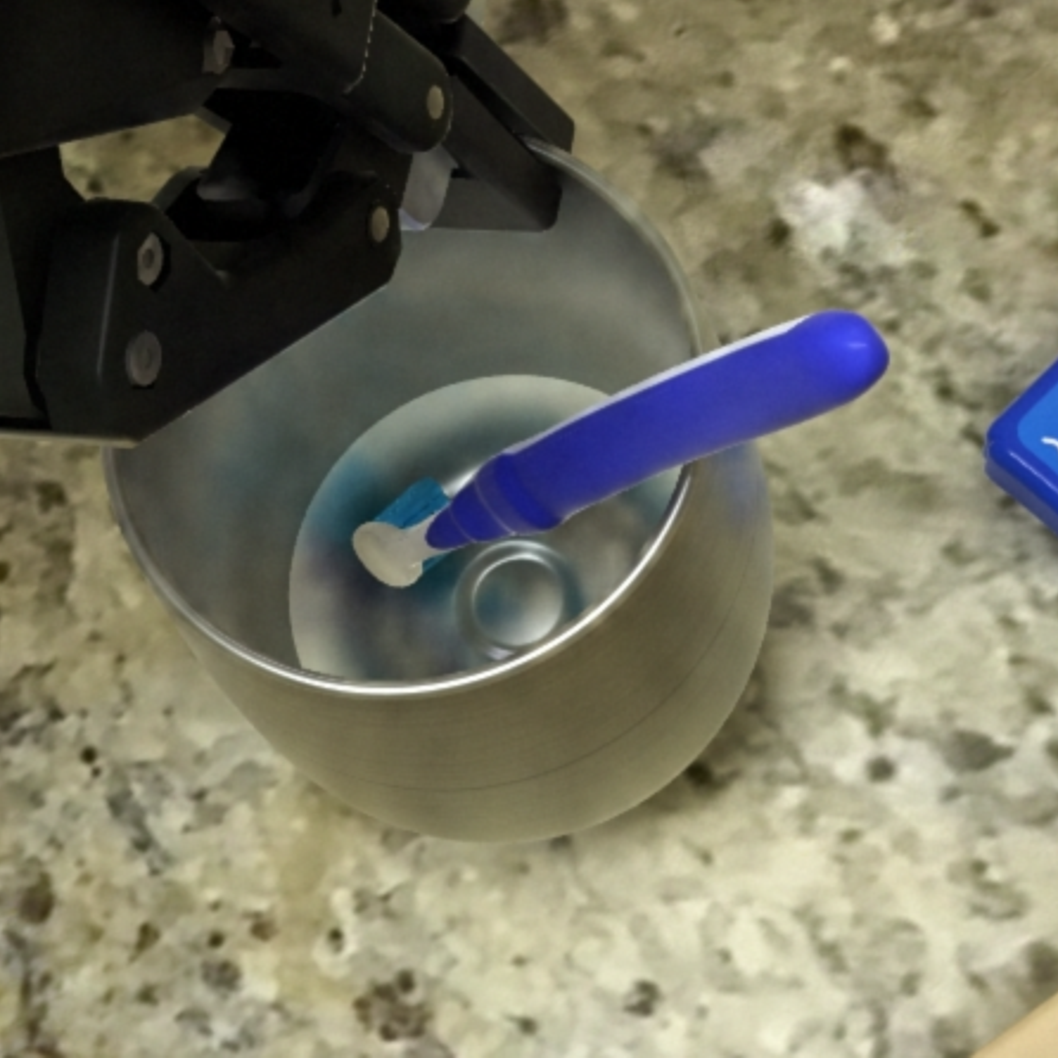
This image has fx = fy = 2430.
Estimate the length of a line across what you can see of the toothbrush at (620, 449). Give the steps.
Real span ≈ 1.1 cm
Edge pixels: (600, 400), (635, 483)
Span in pixels = √((635 - 600)² + (483 - 400)²) = 90 px
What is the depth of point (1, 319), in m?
0.236
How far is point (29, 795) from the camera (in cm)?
42.0
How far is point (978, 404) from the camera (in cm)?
43.8
